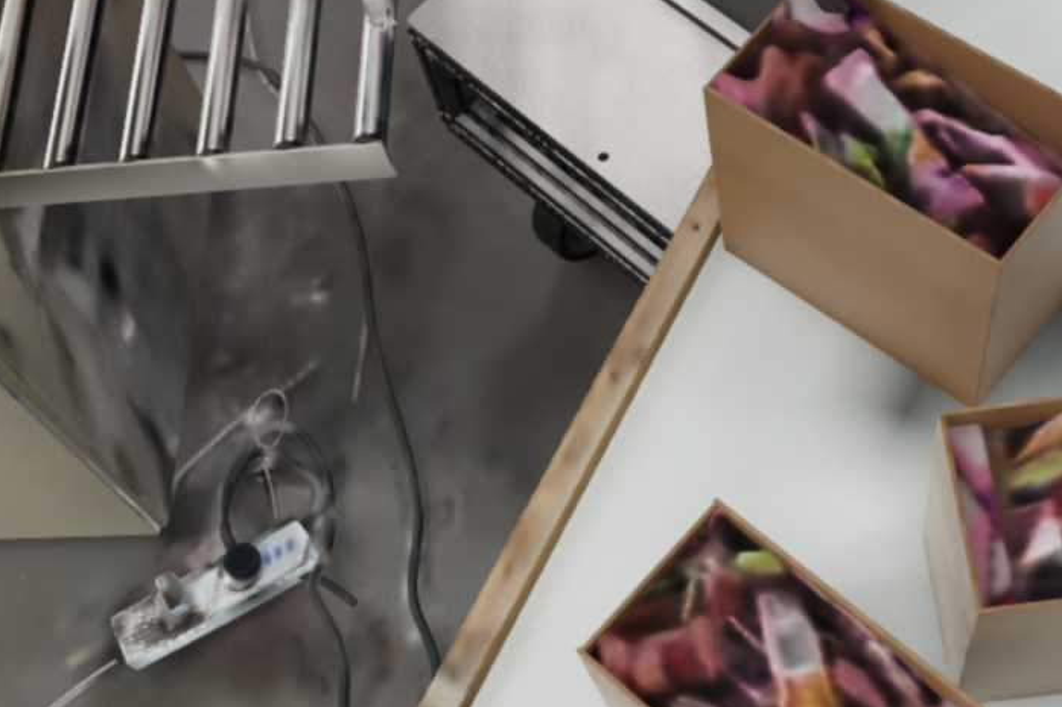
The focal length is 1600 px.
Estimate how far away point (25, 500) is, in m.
1.654
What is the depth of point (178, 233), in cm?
179.6
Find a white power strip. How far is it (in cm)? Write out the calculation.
Pixel: (263, 575)
Endpoints: (117, 639), (308, 537)
Span in pixels = √((308 - 117)² + (639 - 537)²) = 217 px
Physical span ≈ 23.6 cm
Depth = focal length × physical span / span in pixels = 1600 × 23.6 / 217 = 174.0 cm
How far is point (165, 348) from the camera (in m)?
1.744
